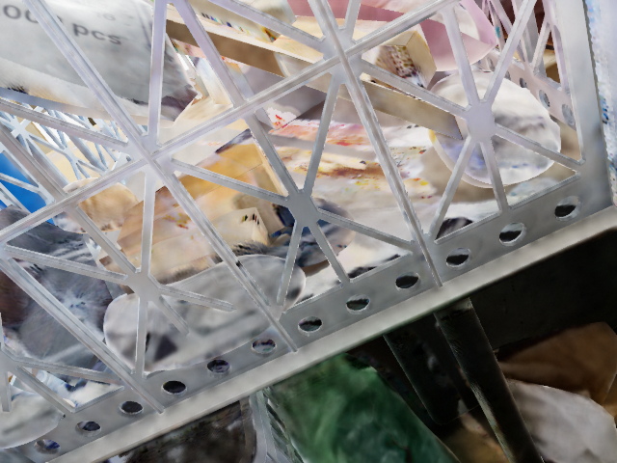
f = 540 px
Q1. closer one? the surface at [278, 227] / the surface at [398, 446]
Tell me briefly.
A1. The surface at [278, 227] is closest.

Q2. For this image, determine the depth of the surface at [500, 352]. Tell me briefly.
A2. Around 483 millimetres.

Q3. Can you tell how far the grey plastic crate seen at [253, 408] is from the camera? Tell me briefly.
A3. Maybe 429 millimetres.

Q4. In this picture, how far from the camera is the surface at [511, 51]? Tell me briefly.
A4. 156 millimetres from the camera.

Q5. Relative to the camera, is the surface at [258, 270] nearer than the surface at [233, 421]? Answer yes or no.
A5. yes

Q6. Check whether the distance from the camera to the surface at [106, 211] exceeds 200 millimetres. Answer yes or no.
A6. yes

